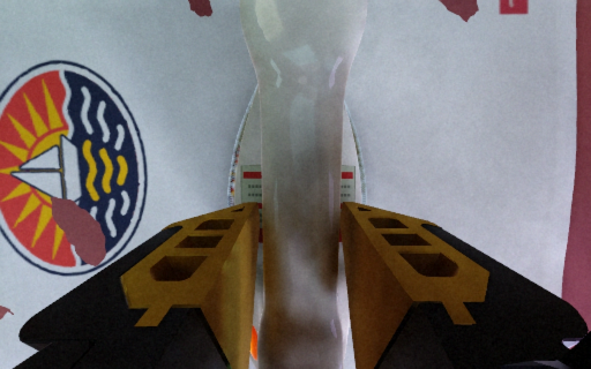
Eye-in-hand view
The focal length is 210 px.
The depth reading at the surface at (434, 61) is 17.9 centimeters.
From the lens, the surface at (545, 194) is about 18.1 centimeters away.
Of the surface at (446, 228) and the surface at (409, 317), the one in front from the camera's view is the surface at (409, 317).
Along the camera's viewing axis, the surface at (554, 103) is 17.8 centimeters out.
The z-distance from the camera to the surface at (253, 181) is 13.0 centimeters.
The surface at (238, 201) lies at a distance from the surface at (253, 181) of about 1.7 centimeters.
